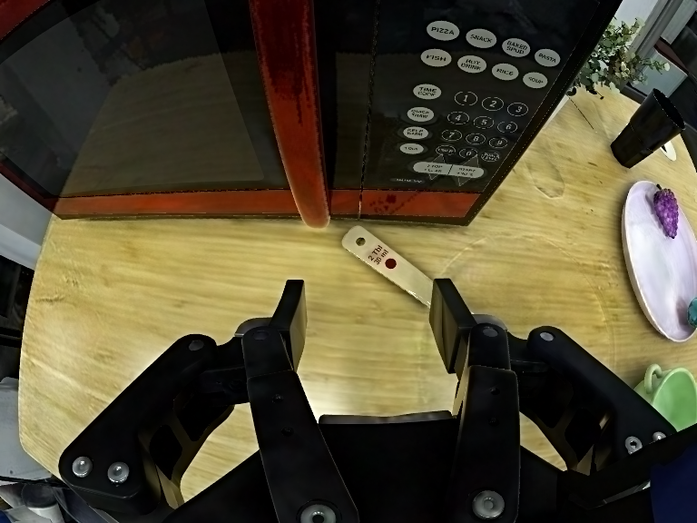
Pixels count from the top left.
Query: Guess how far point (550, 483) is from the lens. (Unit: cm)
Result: ~3.8cm
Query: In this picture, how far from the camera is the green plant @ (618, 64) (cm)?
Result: ~19.3cm
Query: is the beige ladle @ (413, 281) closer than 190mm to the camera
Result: no
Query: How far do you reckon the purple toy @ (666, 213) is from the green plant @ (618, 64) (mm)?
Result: ~247mm
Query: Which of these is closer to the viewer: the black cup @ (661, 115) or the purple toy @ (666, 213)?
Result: the black cup
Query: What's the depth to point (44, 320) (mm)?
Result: ~259mm
